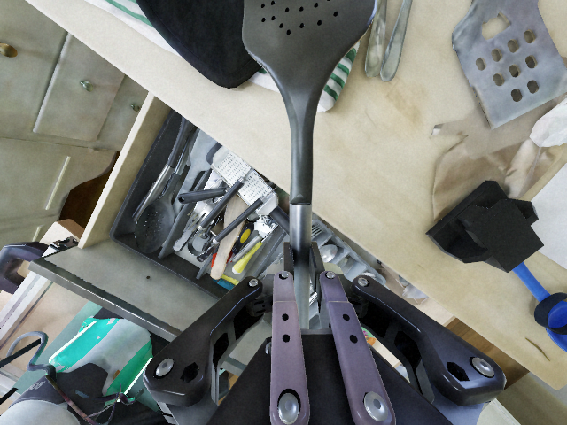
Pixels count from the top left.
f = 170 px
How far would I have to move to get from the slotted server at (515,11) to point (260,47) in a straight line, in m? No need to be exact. I get 0.30 meters.
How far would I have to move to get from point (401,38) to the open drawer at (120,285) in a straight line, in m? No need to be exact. I get 0.59 meters.
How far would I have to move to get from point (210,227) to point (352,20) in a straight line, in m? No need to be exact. I get 0.42 meters.
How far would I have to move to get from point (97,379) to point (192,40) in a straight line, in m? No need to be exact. I get 0.55 meters.
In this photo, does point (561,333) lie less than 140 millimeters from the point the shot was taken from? No.
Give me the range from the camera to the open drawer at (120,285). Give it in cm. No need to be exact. It's 35 centimeters away.
